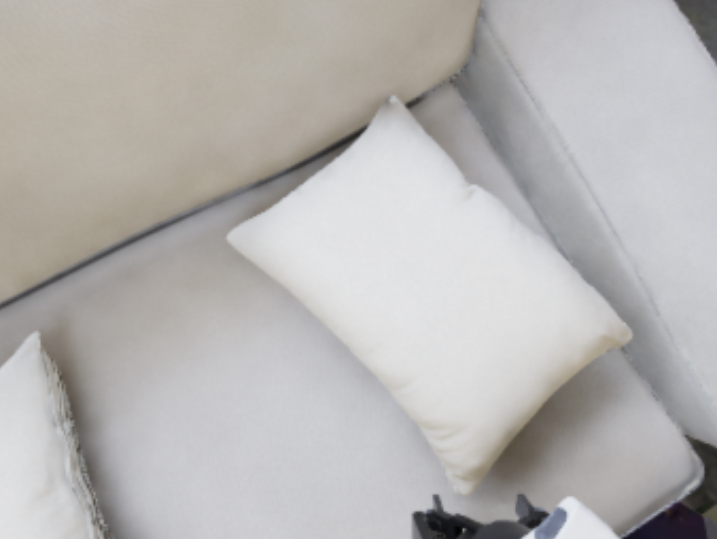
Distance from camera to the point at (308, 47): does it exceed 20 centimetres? Yes.
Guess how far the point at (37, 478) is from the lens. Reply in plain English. Looking through the camera, the point at (37, 478) is about 60.4 centimetres away.
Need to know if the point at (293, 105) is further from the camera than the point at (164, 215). No.
